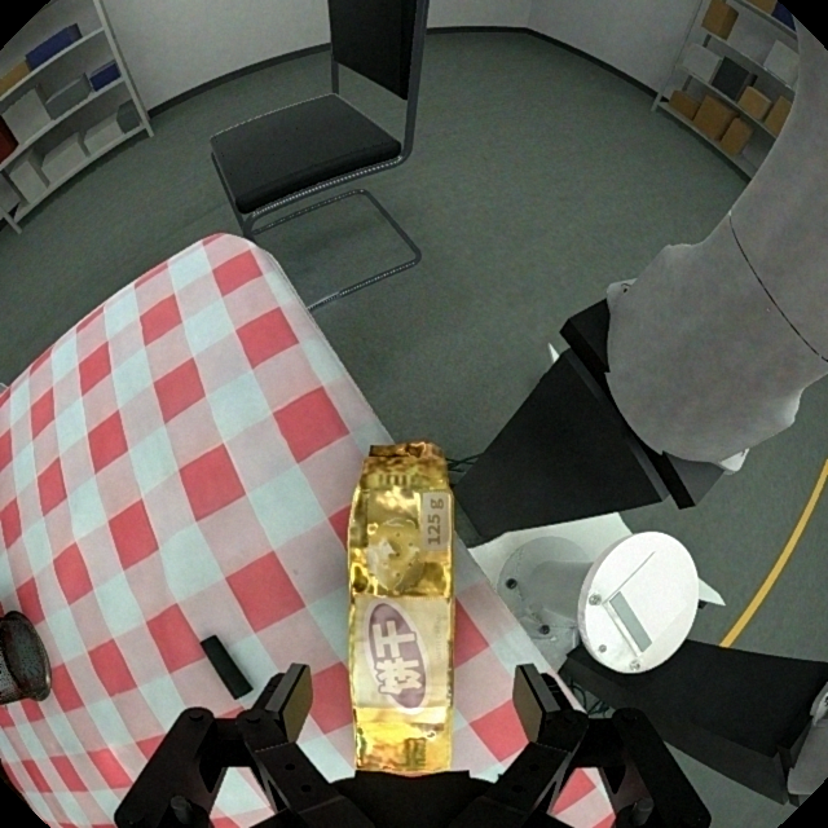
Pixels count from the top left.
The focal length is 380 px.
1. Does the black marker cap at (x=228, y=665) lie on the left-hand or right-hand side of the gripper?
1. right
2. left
2
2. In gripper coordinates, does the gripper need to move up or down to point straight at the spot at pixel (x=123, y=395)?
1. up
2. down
1
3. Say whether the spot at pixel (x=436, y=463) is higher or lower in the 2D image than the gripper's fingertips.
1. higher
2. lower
1
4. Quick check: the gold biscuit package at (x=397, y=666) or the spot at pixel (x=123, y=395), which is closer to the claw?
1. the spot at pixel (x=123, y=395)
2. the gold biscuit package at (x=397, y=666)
2
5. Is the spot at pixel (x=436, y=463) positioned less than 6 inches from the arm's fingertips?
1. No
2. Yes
2
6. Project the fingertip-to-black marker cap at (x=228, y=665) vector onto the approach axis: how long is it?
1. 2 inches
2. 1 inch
1
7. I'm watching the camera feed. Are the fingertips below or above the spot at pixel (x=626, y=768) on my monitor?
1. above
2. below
1
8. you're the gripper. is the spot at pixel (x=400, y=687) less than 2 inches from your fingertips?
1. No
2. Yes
2
